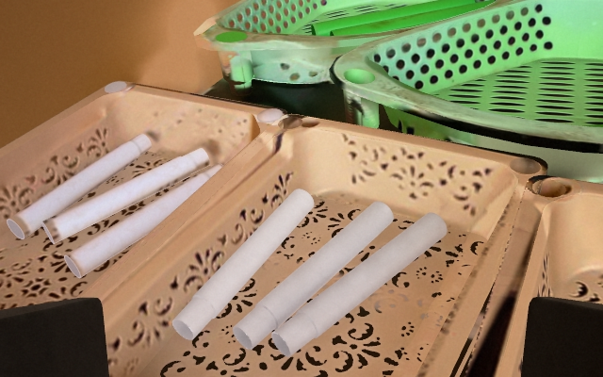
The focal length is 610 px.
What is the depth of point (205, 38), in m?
0.611
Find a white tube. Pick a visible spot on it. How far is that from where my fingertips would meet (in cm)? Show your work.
Where the fingertips would meet: pixel (315, 342), depth ≈ 8.3 cm
White tube: pixel (307, 317), depth ≈ 34.0 cm
Forward = object depth − fingertip depth = 34.0 − 8.3 = 25.7 cm
Right of the fingertips ≈ 0.2 cm
Down from the fingertips ≈ 5.1 cm
Distance = √(forward² + right² + down²) = √(25.7² + 0.2² + 5.1²) = 26.2 cm
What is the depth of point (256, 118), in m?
0.470
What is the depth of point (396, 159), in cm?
42.1
